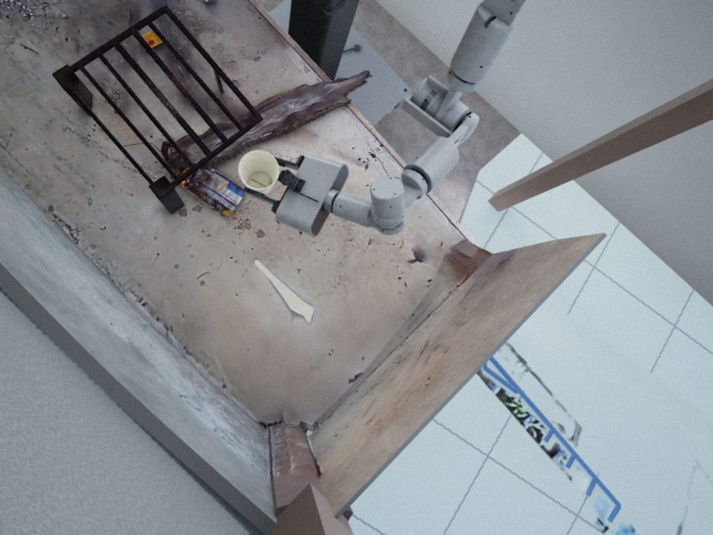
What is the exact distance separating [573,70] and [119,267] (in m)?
2.257

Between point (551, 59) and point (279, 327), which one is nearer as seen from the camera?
point (279, 327)

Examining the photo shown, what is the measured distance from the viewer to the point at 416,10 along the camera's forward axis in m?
2.345

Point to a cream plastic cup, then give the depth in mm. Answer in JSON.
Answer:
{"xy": [260, 164], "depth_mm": 1137}

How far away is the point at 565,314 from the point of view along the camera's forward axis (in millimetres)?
2343

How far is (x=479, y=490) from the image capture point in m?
2.194

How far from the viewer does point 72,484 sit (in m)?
0.439

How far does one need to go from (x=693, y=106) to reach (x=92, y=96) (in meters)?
1.429

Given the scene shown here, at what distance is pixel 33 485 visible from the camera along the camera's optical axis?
394 mm

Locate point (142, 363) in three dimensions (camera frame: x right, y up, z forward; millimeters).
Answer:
(-352, -158, 843)

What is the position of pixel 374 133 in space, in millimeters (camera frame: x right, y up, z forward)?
(48, 346, 1325)

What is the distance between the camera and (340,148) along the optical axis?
1.301m

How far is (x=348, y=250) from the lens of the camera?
128.0cm

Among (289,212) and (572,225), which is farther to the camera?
(572,225)

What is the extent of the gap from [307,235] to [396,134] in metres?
1.167

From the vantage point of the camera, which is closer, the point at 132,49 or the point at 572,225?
the point at 132,49

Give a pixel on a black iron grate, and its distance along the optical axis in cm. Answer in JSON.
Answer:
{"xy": [166, 189], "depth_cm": 106.6}

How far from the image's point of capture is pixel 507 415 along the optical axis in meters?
2.248

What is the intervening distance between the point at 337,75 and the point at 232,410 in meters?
1.343
